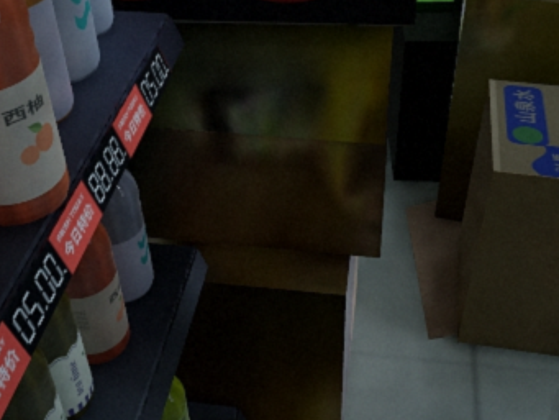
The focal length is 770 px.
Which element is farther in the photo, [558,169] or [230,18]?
[558,169]

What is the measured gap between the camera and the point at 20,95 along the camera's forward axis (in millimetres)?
444

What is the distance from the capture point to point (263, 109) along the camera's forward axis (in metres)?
0.868

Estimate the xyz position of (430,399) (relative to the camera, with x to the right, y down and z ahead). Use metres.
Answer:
(0.249, 0.312, 1.288)

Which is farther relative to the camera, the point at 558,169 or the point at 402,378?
the point at 402,378

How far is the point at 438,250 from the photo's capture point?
1.548 m

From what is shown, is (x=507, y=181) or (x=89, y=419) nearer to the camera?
(x=89, y=419)

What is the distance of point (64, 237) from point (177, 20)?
1.202ft

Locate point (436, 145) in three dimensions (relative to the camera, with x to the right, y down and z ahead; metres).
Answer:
(0.340, -0.140, 1.658)

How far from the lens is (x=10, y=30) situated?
0.422 meters

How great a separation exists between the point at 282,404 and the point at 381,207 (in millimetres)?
343

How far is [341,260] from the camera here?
987 millimetres

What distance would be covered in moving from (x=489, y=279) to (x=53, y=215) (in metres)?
0.903

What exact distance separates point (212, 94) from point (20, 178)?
417 mm

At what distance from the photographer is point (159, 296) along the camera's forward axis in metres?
0.858

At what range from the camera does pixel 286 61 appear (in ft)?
2.700

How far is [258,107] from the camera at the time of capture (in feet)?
2.846
